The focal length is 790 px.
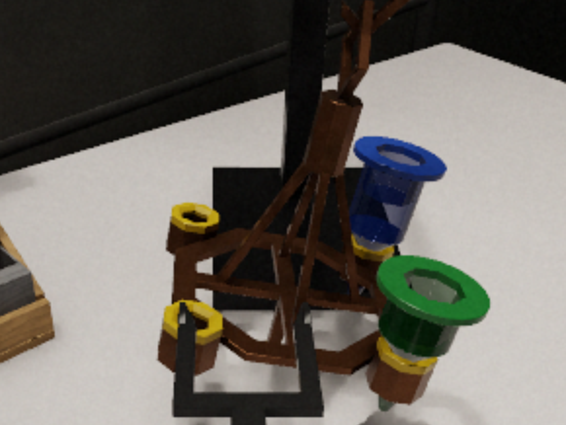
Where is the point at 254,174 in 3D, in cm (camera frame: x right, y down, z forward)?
(-2.0, -2.5, 54.9)

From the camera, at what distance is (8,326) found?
0.380 metres

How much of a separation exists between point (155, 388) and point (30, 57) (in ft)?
2.306

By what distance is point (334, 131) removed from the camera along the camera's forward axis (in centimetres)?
31.4

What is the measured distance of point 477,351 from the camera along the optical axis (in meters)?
0.416

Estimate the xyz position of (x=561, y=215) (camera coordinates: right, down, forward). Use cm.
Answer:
(18.4, 0.4, 54.7)

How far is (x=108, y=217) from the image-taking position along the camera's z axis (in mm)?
516

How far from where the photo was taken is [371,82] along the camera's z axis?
744 millimetres

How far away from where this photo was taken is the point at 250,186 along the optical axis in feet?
1.752

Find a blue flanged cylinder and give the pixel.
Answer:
(373, 199)

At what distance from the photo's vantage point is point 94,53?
1.051 m

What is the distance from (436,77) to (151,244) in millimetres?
380

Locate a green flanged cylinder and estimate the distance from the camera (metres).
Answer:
(408,330), 0.301 metres

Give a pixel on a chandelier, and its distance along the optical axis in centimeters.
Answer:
[330,158], 31.9 centimeters

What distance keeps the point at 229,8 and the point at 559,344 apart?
89.3cm

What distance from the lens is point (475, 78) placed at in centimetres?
76.3
